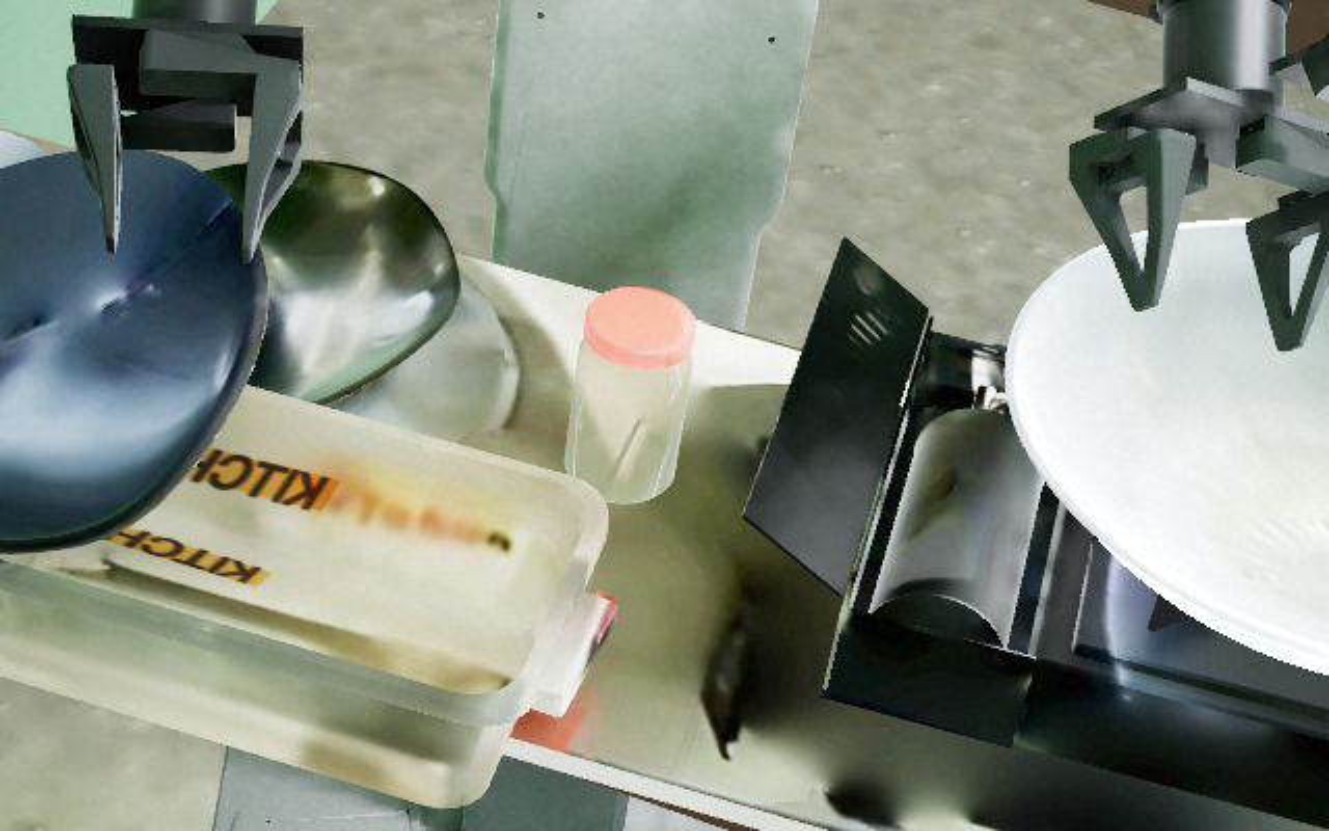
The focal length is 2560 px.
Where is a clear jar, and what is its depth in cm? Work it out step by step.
Position in the image: (613, 397)
Edges: (569, 417), (680, 432)
Size in the image = sqrt((680 - 569)^2 + (432 - 417)^2) = 112 px
True size ≈ 5.7 cm
Depth = focal length * true size / size in the image = 2560 * 5.7 / 112 = 130.3 cm
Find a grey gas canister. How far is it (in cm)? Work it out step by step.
Position in the image: (931, 551)
Edges: (899, 503), (1029, 538)
Size in the image = sqrt((1029 - 899)^2 + (538 - 503)^2) = 135 px
True size ≈ 6.5 cm
Depth = focal length * true size / size in the image = 2560 * 6.5 / 135 = 123.3 cm
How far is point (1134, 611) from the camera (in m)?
1.193
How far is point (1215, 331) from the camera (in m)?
1.287
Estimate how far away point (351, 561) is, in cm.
124.5
